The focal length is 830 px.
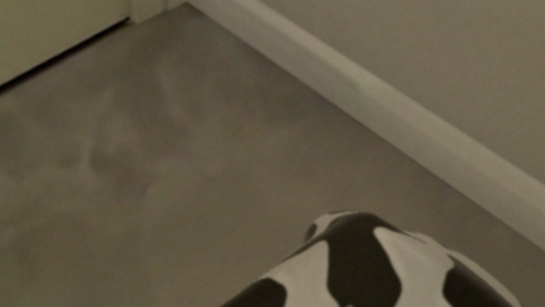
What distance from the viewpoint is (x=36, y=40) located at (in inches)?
47.37

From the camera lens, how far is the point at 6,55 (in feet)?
3.87

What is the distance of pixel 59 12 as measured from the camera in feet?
3.96

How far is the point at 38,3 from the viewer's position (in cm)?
117.1

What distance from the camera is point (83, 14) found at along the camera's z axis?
4.064ft
